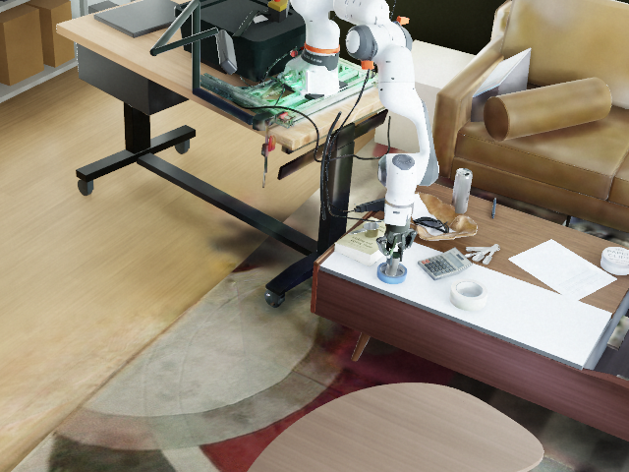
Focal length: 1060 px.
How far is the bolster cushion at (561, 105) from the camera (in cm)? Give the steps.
True size ≈ 52.5 cm
Endpoints: (483, 121), (611, 96)
Size in the image = √((611 − 483)² + (121 − 96)²) = 130 px
Distance from the camera = focal length × true size / size in the image = 1060 × 52.5 / 130 = 428.1 cm
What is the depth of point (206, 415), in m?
3.31
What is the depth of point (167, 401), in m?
3.35
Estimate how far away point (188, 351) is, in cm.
356.4
